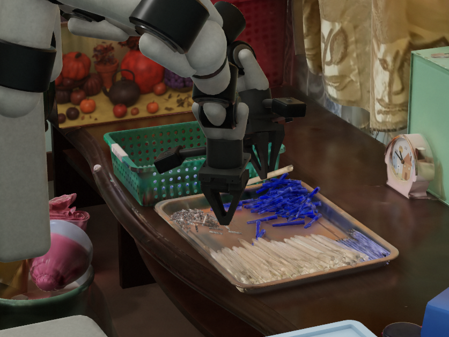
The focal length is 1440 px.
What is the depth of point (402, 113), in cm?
271.3
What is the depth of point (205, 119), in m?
2.15
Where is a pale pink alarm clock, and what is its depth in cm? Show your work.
Location: (407, 148)
Opposite edges: (407, 134), (412, 198)
Size in pixels = √((412 - 407)² + (198 - 134)²) = 64 px
True size ≈ 11.6 cm
Depth = focal length · true size / size in pixels = 1440 · 11.6 / 64 = 261.0 cm
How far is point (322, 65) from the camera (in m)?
3.00
